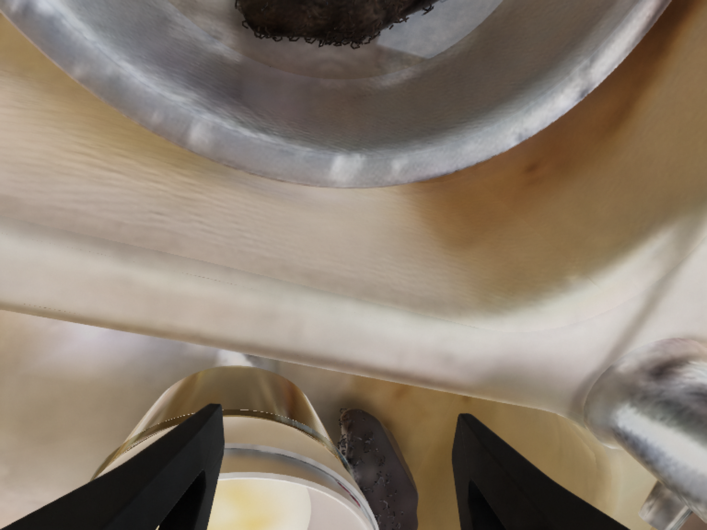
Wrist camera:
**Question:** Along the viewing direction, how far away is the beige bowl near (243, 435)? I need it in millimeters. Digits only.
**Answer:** 214

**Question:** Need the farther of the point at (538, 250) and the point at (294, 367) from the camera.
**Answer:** point at (294, 367)

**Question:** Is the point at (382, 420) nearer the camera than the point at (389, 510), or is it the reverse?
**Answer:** point at (389, 510)

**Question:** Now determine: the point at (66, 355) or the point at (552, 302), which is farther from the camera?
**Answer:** point at (66, 355)

